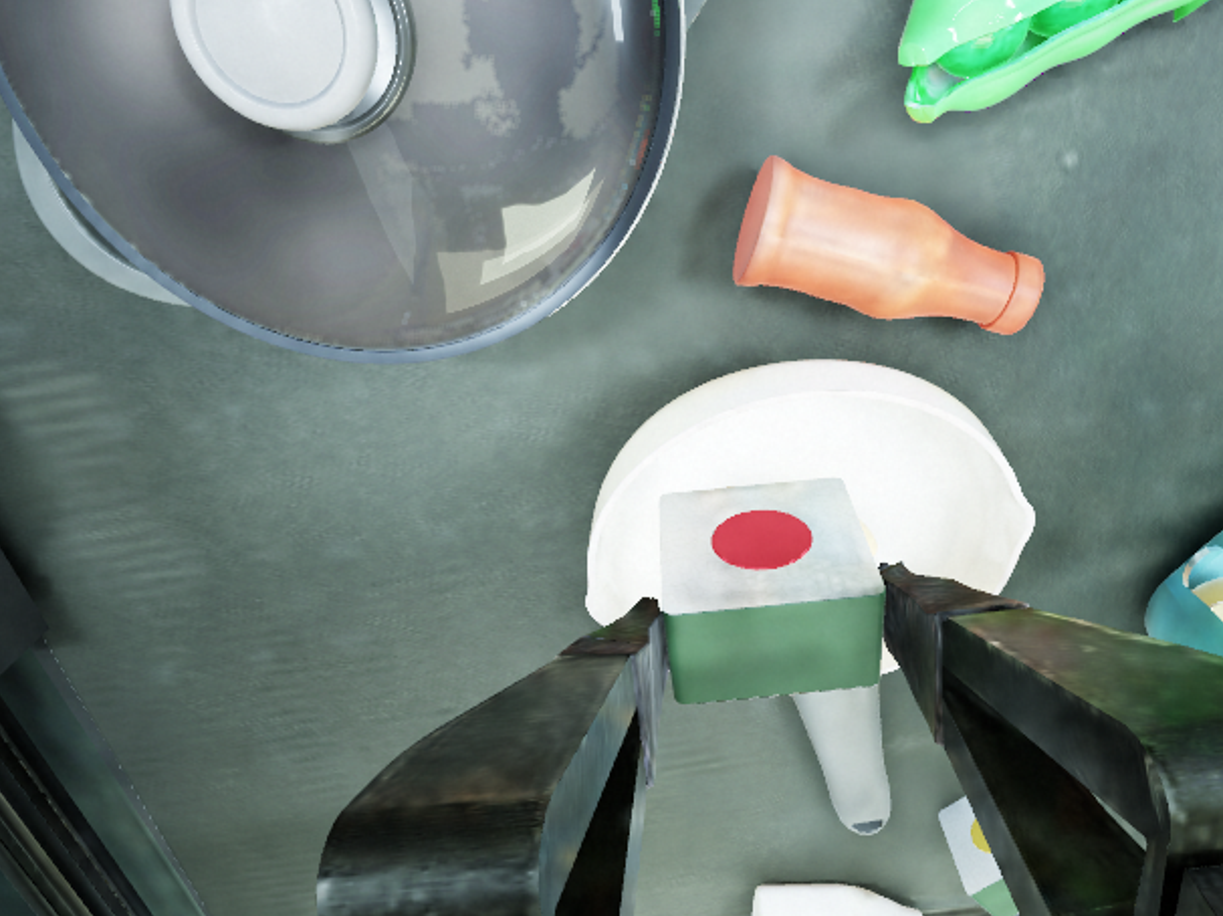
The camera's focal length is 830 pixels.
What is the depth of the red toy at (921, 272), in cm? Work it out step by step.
Actual span ≈ 7.6 cm
Opposite edges: (745, 216), (1035, 309)
Span in pixels = √((1035 − 745)² + (309 − 216)²) = 305 px
Depth = focal length × actual span ÷ span in pixels = 830 × 7.6 ÷ 305 = 20.7 cm
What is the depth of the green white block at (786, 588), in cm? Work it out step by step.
Actual span ≈ 3.7 cm
Opposite edges: (662, 600), (881, 579)
Span in pixels = √((881 − 662)² + (600 − 579)²) = 220 px
Depth = focal length × actual span ÷ span in pixels = 830 × 3.7 ÷ 220 = 14.0 cm
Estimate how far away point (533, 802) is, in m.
0.075
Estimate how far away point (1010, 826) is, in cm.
11.0
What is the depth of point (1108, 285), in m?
0.231
